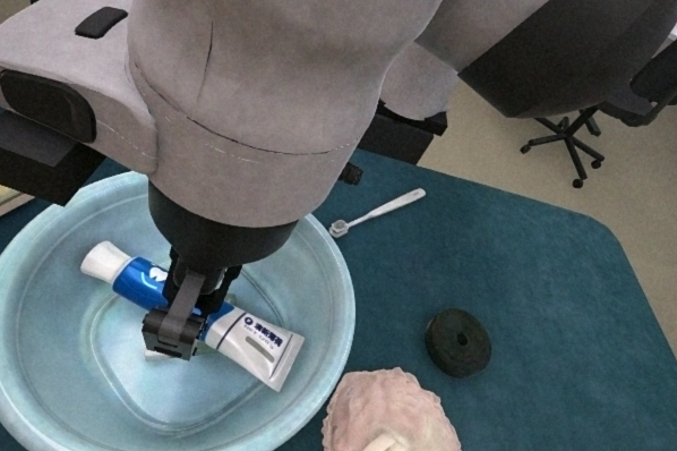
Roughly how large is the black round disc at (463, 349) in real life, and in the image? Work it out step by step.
Actual size ≈ 7.9 cm
Edge pixels: (432, 318), (483, 369)
Size in pixels = √((483 − 432)² + (369 − 318)²) = 72 px
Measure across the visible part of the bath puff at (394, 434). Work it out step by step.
Actual size ≈ 11.5 cm
Edge pixels: (322, 434), (456, 434)
Size in pixels = 456 − 322 = 134 px
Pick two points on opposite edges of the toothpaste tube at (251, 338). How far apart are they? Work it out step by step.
Actual size ≈ 4.2 cm
Edge pixels: (238, 364), (261, 319)
Size in pixels = √((261 − 238)² + (364 − 319)²) = 51 px
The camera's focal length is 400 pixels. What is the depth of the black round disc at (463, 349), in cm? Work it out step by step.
Depth = focal length × actual size ÷ size in pixels = 400 × 7.9 ÷ 72 = 43.9 cm
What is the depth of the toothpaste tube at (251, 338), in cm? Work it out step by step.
Depth = focal length × actual size ÷ size in pixels = 400 × 4.2 ÷ 51 = 32.9 cm
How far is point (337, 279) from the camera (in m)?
0.360
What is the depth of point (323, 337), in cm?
35.2
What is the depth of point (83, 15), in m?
0.144
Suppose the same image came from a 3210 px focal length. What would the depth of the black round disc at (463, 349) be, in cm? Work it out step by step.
Depth = focal length × actual size ÷ size in pixels = 3210 × 7.9 ÷ 72 = 352.2 cm
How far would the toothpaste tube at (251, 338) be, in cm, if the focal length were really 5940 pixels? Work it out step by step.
Depth = focal length × actual size ÷ size in pixels = 5940 × 4.2 ÷ 51 = 489.2 cm
